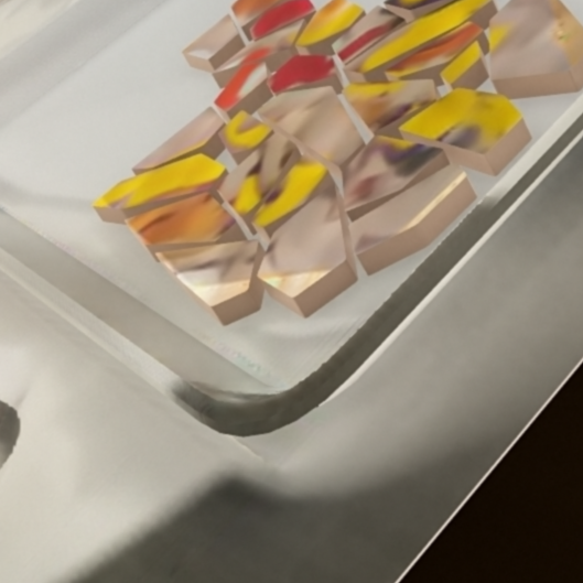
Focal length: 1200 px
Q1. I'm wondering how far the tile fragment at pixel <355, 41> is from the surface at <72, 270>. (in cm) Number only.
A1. 9.8

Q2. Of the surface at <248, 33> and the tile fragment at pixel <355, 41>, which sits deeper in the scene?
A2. surface at <248, 33>

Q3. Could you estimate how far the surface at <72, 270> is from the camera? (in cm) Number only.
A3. 29.5

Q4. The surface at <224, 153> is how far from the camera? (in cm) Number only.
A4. 31.9

